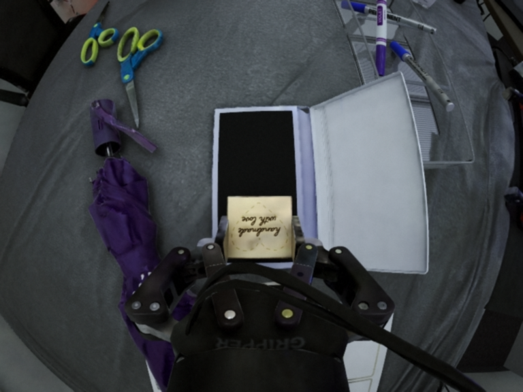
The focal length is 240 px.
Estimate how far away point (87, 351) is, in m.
0.248
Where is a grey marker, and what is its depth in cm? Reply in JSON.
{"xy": [430, 82], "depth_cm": 22.2}
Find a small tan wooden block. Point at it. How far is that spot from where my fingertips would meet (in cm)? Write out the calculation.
Where the fingertips would meet: at (259, 224), depth ≈ 19.6 cm
Small tan wooden block: at (267, 226), depth ≈ 18.1 cm
Forward = object depth − fingertip depth = 18.1 − 19.6 = -1.5 cm
Right of the fingertips ≈ 0.6 cm
Down from the fingertips ≈ 0.0 cm
Total distance = √(forward² + right² + down²) = √((-1.5)² + 0.6² + 0.0²) = 1.6 cm
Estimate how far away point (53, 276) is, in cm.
26.4
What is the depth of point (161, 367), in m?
0.175
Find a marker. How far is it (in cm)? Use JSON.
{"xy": [425, 28], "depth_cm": 23.5}
